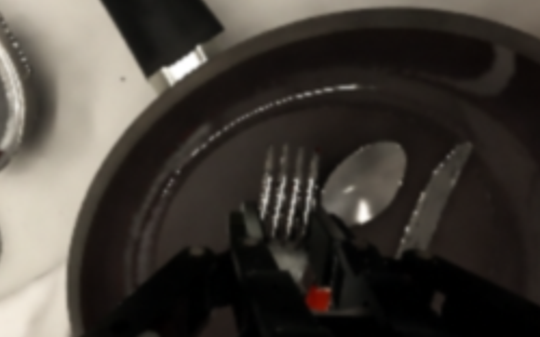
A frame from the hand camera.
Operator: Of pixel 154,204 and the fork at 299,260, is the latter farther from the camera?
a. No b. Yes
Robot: a.
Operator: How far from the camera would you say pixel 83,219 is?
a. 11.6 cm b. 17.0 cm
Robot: b.
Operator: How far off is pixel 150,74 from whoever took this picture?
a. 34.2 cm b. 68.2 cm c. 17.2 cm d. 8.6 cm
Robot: c.
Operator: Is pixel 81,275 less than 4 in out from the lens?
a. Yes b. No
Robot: b.
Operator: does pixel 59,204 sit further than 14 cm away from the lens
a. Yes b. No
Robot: a.
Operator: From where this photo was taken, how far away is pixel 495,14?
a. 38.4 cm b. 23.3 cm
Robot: b.
